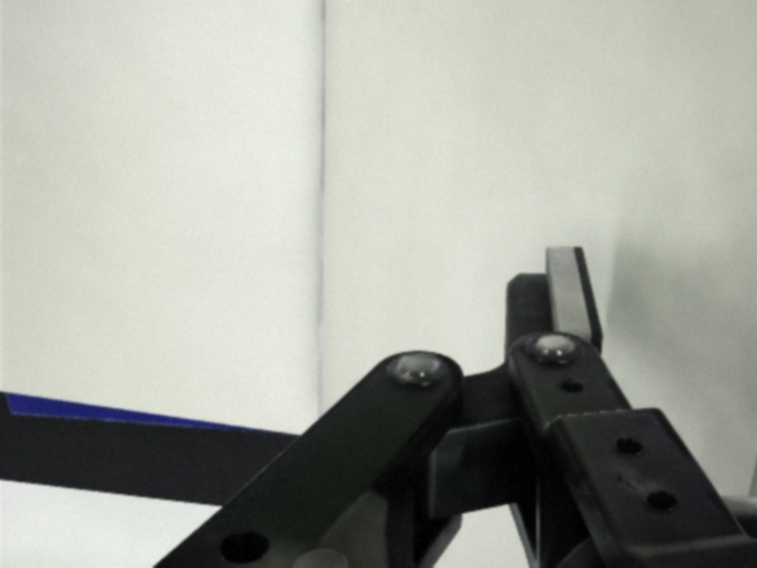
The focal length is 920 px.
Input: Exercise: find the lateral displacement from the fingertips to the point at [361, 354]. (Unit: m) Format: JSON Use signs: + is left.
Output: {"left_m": 0.073}
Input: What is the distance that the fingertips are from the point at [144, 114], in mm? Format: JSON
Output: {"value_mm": 194}
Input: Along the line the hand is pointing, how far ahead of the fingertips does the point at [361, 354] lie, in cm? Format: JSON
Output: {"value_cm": 9.3}
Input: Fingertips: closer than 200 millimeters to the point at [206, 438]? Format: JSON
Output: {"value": false}
